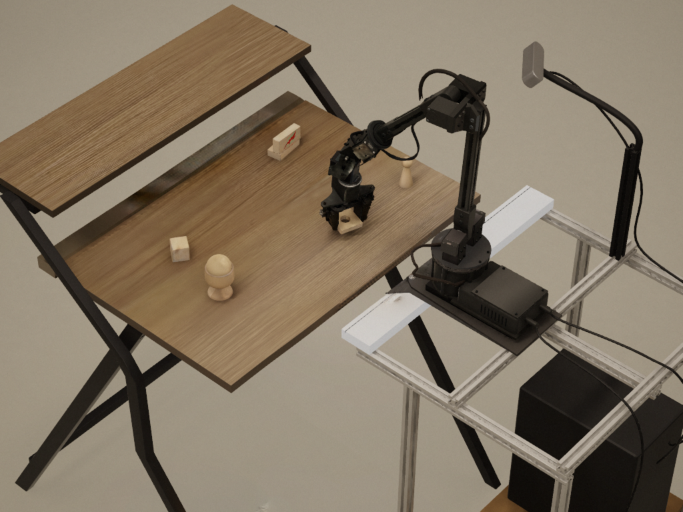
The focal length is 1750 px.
<question>Check: the point at 377,351 nearer than 5 ft to camera? Format: JSON</question>
<answer>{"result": false}</answer>
<question>The wooden ball located at 217,263 is how far from the camera? [feet] Format: JSON</question>
<answer>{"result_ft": 9.3}</answer>
<question>depth of the wooden cube located at 177,251
[feet] Format: JSON</question>
<answer>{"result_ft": 9.6}</answer>
<question>What is the depth value of the wooden block located at 282,145? [feet] Format: JSON</question>
<answer>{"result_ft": 10.3}</answer>
